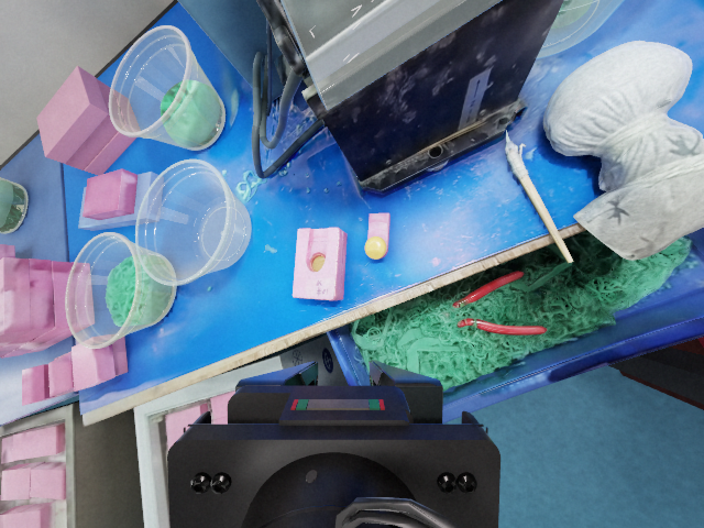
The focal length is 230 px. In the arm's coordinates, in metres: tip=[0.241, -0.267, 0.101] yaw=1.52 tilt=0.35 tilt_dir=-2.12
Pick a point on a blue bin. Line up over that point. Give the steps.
Blue bin: pixel (611, 345)
Spot straight below the gripper: (382, 333)
Gap right in the picture ≈ 0.227 m
Gap up in the picture ≈ 0.009 m (as if seen from straight overhead; perspective puts the point's pixel below the landing spot)
Picture right, in the arm's axes = (cos(yaw), sin(yaw)) = (cos(1.52), sin(1.52)) = (0.051, 0.999)
Picture up, in the arm's axes = (-sin(yaw), cos(yaw)) = (-0.999, 0.051)
Move = gap right * picture right + gap up * picture up = 0.227 * (0.051, 0.999) + 0.009 * (-0.999, 0.051) = (0.003, 0.227) m
Target = tip + move = (0.241, -0.267) + (0.003, 0.227) = (0.244, -0.040) m
Distance to move = sqrt(0.003^2 + 0.227^2) = 0.227 m
Lined up to begin with (within 0.02 m)? 0.227 >= 0.02, so no
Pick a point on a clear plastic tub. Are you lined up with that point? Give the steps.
Clear plastic tub: pixel (183, 228)
Spot straight below the gripper: (382, 333)
Gap right in the picture ≈ -0.237 m
Gap up in the picture ≈ 0.141 m
Picture right, in the arm's axes = (cos(yaw), sin(yaw)) = (cos(1.52), sin(1.52)) = (0.051, 0.999)
Picture up, in the arm's axes = (-sin(yaw), cos(yaw)) = (-0.999, 0.051)
Move = gap right * picture right + gap up * picture up = -0.237 * (0.051, 0.999) + 0.141 * (-0.999, 0.051) = (-0.153, -0.230) m
Target = tip + move = (0.241, -0.267) + (-0.153, -0.230) = (0.088, -0.497) m
Distance to move = sqrt((-0.153)^2 + (-0.230)^2) = 0.276 m
Lined up (within 0.02 m)? 0.276 >= 0.02, so no
